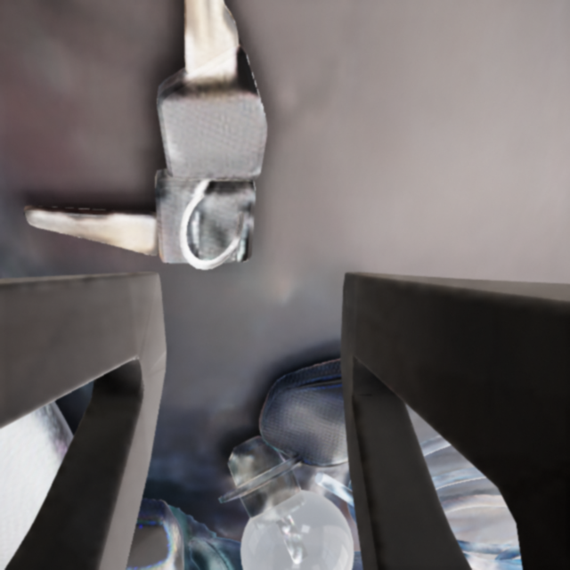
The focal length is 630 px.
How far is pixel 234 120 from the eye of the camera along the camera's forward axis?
113mm

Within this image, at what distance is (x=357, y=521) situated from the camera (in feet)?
0.240

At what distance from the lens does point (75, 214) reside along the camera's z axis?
0.124 m

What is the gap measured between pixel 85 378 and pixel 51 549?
0.020 metres

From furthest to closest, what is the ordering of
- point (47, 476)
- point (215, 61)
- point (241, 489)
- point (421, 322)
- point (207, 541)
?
point (207, 541) > point (241, 489) > point (47, 476) > point (215, 61) > point (421, 322)

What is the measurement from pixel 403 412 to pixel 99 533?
3.6cm

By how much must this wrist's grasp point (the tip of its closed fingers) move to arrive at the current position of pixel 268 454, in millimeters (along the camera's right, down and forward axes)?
(0, 43, 88)

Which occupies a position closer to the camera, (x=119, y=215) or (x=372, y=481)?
(x=372, y=481)

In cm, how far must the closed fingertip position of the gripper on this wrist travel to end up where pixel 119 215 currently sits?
4.9

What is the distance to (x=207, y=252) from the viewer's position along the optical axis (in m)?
0.130

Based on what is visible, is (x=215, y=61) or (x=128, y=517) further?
(x=215, y=61)

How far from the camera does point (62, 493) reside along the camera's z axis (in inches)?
2.62

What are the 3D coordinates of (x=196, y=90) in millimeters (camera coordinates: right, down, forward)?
(-15, -34, 109)

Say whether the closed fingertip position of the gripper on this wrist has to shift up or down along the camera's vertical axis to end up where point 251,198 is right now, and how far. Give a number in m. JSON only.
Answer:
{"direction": "up", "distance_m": 0.022}

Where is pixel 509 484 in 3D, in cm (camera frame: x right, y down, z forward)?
(1.0, 0.9, 2.9)

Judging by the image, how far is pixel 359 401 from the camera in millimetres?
75

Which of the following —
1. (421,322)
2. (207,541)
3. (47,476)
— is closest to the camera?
(421,322)

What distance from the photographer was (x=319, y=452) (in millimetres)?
175

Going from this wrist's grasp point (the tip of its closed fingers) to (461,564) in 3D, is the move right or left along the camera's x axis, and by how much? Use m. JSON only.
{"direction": "right", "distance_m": 0.022}

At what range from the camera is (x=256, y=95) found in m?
0.111

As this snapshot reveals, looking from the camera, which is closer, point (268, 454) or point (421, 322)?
point (421, 322)

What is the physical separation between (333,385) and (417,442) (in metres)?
0.090

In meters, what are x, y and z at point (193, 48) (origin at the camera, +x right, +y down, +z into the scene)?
(-0.015, -0.040, 0.106)

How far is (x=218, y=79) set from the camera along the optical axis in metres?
0.108

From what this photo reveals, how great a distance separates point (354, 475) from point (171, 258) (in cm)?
6.9
